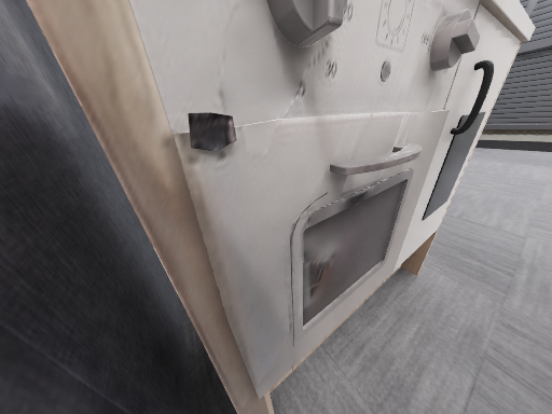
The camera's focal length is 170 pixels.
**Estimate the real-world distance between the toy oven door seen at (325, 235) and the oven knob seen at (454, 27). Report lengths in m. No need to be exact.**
0.21

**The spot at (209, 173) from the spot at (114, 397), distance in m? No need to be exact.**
0.23

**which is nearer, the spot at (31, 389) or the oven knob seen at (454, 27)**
spot at (31, 389)

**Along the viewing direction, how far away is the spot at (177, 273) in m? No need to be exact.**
0.10

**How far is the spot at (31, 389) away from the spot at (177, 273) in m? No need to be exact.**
0.11

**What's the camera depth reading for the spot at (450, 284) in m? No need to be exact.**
0.56

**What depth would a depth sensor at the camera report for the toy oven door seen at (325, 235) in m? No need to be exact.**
0.17

